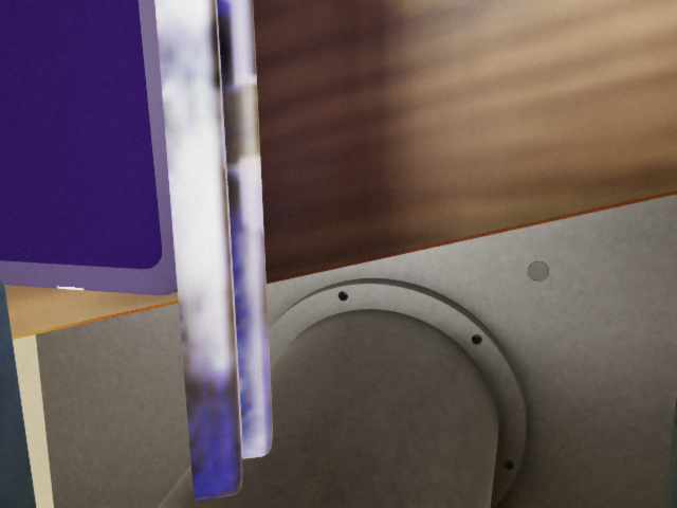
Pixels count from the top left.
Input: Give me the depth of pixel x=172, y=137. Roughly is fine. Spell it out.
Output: six centimetres
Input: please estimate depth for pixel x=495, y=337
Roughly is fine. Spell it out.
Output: forty-nine centimetres
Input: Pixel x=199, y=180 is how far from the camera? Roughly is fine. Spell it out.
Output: seven centimetres
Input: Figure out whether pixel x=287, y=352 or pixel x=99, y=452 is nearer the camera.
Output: pixel x=287, y=352
